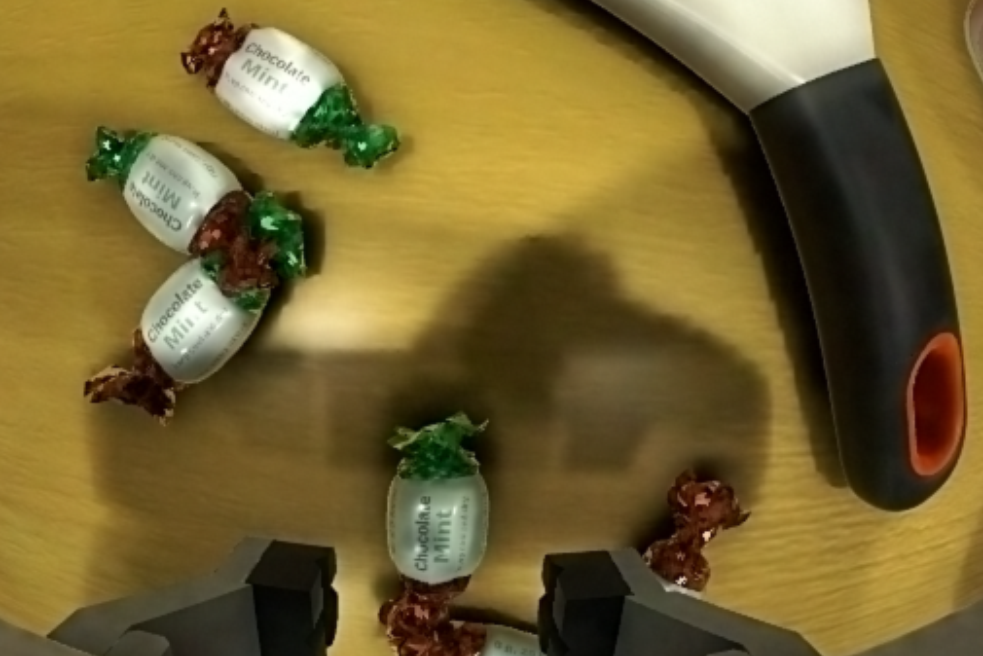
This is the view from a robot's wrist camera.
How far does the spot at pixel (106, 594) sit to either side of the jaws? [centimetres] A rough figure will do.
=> left: 9
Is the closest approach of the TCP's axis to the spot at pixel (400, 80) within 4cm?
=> Nope
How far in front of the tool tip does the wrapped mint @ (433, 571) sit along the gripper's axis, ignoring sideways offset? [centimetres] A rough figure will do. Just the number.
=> 1
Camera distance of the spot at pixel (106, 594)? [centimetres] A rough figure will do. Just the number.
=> 11
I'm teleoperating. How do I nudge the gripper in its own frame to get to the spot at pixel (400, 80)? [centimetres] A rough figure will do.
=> left: 1, up: 9, forward: 3
